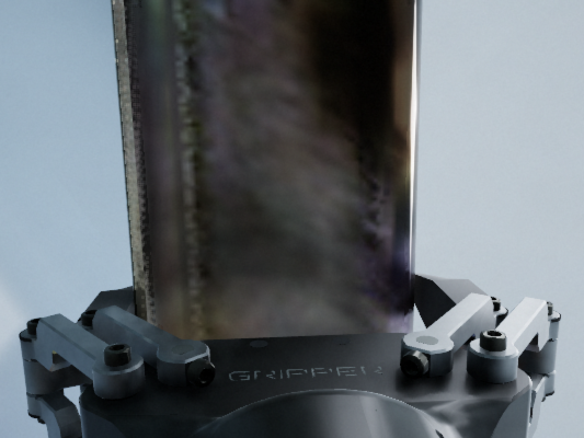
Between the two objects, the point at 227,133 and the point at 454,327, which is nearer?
the point at 454,327

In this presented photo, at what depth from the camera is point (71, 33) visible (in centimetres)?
155.7

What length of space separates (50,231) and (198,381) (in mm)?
1034

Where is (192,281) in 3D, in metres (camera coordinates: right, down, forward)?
(-0.032, 0.020, 0.189)

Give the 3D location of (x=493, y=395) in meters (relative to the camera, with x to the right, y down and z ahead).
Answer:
(0.039, 0.035, 0.115)

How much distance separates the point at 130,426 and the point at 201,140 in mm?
96

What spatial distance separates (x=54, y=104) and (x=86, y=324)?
1.28m

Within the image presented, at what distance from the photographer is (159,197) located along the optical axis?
0.597ft

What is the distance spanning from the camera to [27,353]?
0.15 m

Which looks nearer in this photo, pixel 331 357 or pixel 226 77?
pixel 331 357

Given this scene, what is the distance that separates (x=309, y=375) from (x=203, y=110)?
3.57 inches

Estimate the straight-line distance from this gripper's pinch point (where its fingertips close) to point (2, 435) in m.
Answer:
0.71

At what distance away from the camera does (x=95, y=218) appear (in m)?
1.17

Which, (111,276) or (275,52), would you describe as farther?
(111,276)

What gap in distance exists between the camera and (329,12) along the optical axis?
177mm

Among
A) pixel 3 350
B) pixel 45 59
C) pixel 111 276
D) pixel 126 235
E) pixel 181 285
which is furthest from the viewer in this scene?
pixel 45 59

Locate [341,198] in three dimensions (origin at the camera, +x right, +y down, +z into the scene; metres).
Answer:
(0.016, -0.007, 0.190)

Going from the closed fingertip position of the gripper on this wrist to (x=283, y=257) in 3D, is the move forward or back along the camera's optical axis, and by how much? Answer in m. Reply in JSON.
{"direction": "back", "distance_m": 0.045}

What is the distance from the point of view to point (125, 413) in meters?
0.11

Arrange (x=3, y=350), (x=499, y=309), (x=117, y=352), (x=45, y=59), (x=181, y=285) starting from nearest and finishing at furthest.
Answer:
(x=117, y=352) → (x=499, y=309) → (x=181, y=285) → (x=3, y=350) → (x=45, y=59)

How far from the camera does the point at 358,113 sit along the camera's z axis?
0.607 ft

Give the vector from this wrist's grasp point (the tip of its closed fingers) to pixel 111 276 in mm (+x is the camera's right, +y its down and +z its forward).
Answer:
(-337, 87, 864)

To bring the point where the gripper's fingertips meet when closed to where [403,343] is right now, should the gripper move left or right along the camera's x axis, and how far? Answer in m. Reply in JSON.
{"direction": "right", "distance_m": 0.028}

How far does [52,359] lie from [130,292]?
49 mm

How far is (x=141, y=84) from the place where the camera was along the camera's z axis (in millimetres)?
174

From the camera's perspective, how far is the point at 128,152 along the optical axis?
0.545 feet

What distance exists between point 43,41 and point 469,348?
1.54m
